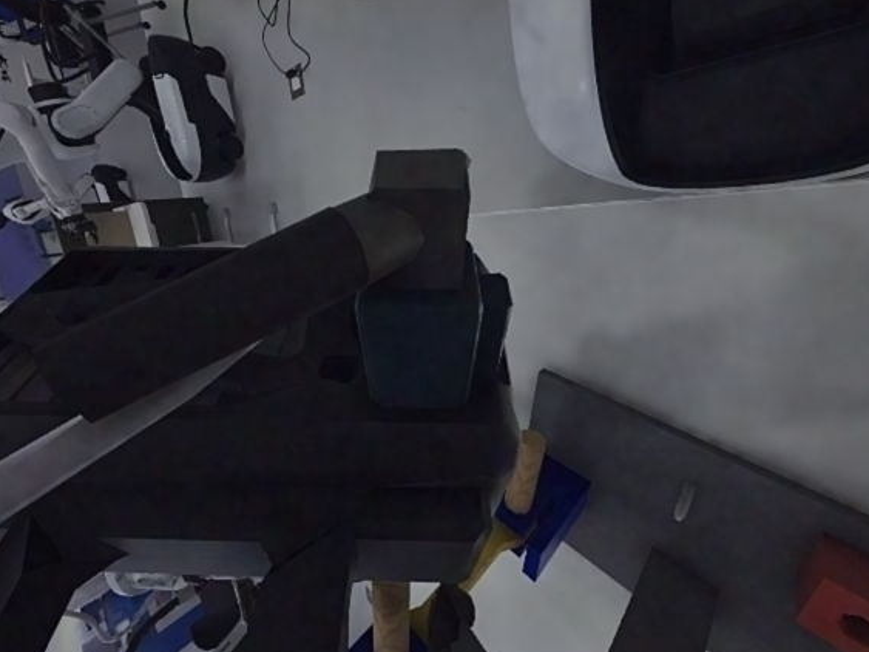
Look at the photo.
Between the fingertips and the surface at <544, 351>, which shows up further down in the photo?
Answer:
In the photo, the fingertips appear further down.
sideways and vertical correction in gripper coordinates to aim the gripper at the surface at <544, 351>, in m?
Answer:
The gripper should go 0.105 m to the right and 0.094 m up.
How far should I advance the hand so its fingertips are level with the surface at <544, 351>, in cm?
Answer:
I'd say 12.2 cm.
